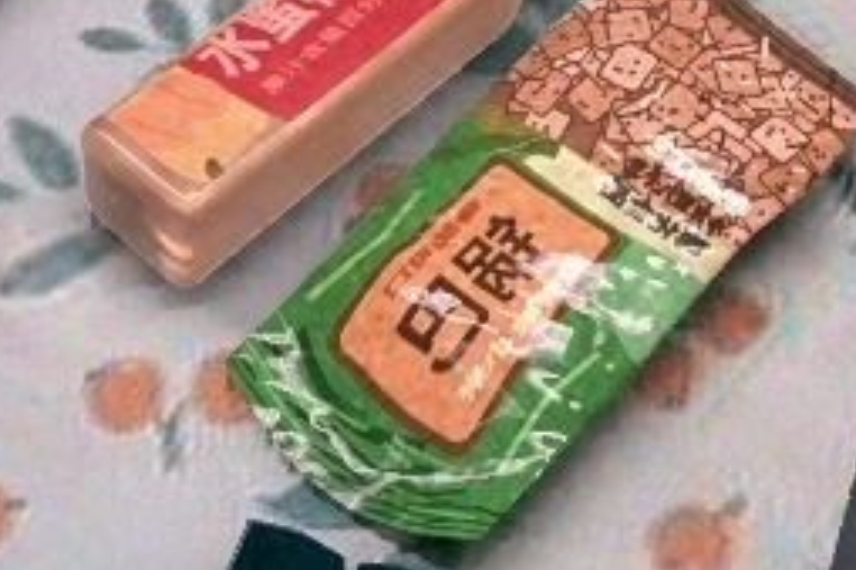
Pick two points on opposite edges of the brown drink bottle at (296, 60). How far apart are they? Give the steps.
Physical span ≈ 5.5 cm
Endpoints: (249, 2), (365, 144)
Span in the image = sqrt((365 - 249)^2 + (144 - 2)^2) = 183 px
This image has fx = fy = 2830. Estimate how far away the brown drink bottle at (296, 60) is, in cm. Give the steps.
Distance from the camera = focal length * physical span / span in the image = 2830 * 5.5 / 183 = 85.1 cm
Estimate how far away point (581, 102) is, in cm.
83.1
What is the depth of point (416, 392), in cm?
78.8
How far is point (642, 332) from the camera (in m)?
0.80
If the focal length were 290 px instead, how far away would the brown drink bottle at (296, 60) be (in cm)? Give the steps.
Distance from the camera = focal length * physical span / span in the image = 290 * 5.5 / 183 = 8.7 cm
